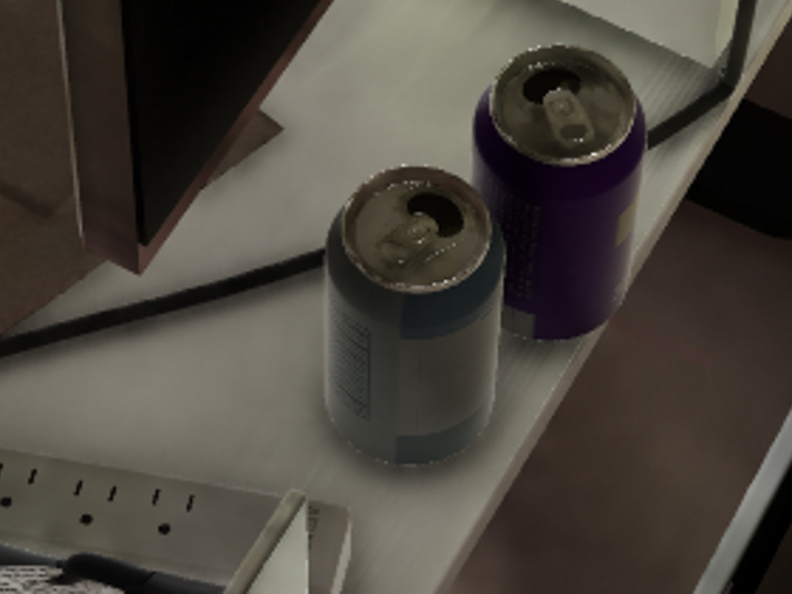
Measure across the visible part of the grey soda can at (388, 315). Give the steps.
Actual size ≈ 6.4 cm
Edge pixels: (325, 315), (500, 315)
Apparent size = 500 − 325 = 175 px
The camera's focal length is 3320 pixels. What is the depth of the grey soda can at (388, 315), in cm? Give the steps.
Distance from the camera = focal length × actual size / apparent size = 3320 × 6.4 / 175 = 121.4 cm
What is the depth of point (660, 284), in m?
2.22
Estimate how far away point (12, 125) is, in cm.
137.4
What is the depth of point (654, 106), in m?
1.39
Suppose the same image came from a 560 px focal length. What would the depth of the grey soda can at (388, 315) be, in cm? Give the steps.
Distance from the camera = focal length × actual size / apparent size = 560 × 6.4 / 175 = 20.5 cm
